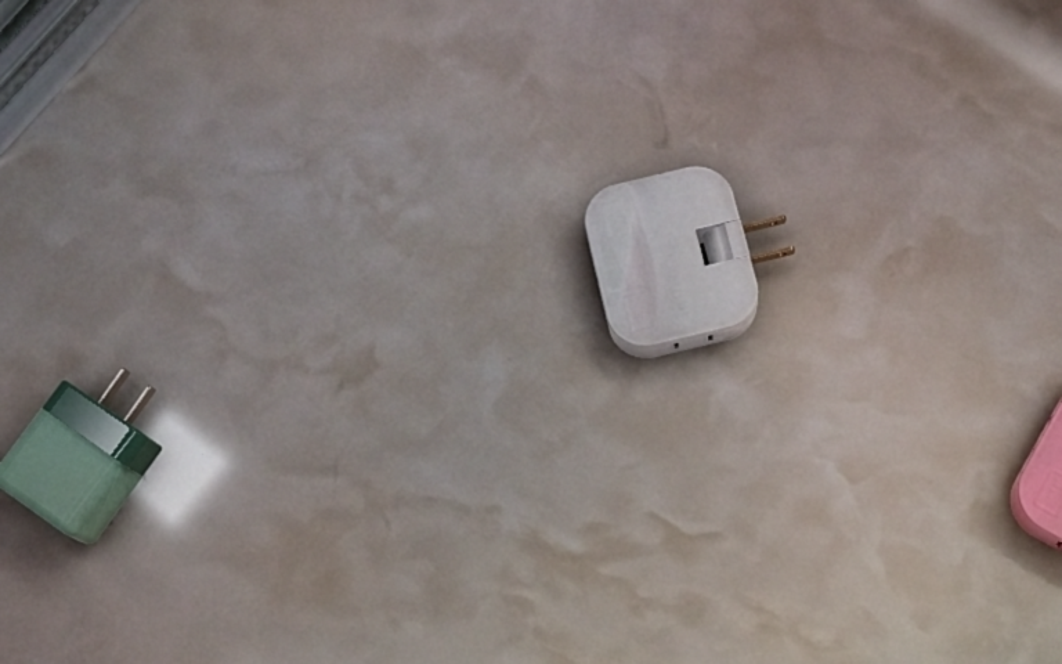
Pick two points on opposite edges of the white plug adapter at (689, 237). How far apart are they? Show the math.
Actual size: about 6.7 cm
Edge pixels: (673, 170), (714, 342)
Size in pixels = sqrt((714 - 673)^2 + (342 - 170)^2) = 177 px
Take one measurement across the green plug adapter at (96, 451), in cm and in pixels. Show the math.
Actual size: about 4.4 cm
Edge pixels: (40, 410), (138, 482)
Size in pixels = sqrt((138 - 40)^2 + (482 - 410)^2) = 122 px
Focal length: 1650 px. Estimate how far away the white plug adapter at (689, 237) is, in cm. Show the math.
Distance = focal length * actual size / size in pixels = 1650 * 6.7 / 177 = 62.5 cm
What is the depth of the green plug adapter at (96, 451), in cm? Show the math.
Distance = focal length * actual size / size in pixels = 1650 * 4.4 / 122 = 59.5 cm
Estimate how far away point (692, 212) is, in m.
0.611
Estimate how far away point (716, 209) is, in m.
0.610
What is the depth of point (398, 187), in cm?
64.5
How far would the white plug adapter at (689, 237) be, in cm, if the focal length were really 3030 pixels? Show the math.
Distance = focal length * actual size / size in pixels = 3030 * 6.7 / 177 = 114.7 cm
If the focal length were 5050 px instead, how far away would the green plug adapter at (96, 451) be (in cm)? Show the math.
Distance = focal length * actual size / size in pixels = 5050 * 4.4 / 122 = 182.1 cm
